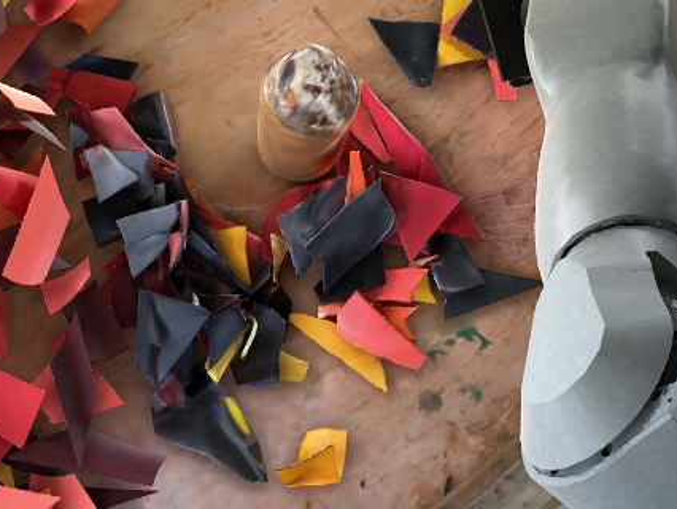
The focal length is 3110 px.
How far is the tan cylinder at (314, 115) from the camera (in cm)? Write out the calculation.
Physical size ≈ 6.6 cm
Edge pixels: (259, 95), (348, 128)
Size in pixels = sqrt((348 - 259)^2 + (128 - 95)^2) = 95 px
Distance = focal length * physical size / size in pixels = 3110 * 6.6 / 95 = 216.1 cm
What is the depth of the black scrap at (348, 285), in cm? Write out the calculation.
Physical size ≈ 5.4 cm
Edge pixels: (322, 302), (384, 262)
Size in pixels = sqrt((384 - 322)^2 + (302 - 262)^2) = 74 px
Distance = focal length * physical size / size in pixels = 3110 * 5.4 / 74 = 226.9 cm
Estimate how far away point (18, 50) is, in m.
2.272
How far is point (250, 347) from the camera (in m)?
2.160
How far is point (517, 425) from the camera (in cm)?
215.5
